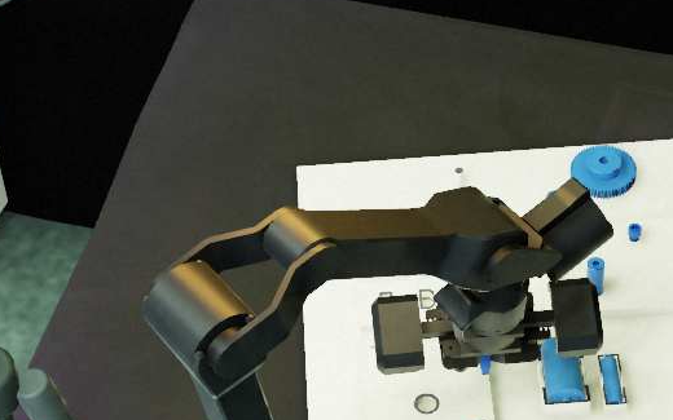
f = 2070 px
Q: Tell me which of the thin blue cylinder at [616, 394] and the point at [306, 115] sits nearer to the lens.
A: thin blue cylinder at [616, 394]
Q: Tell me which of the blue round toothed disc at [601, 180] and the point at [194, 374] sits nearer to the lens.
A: point at [194, 374]
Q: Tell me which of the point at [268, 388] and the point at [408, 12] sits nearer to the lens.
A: point at [268, 388]
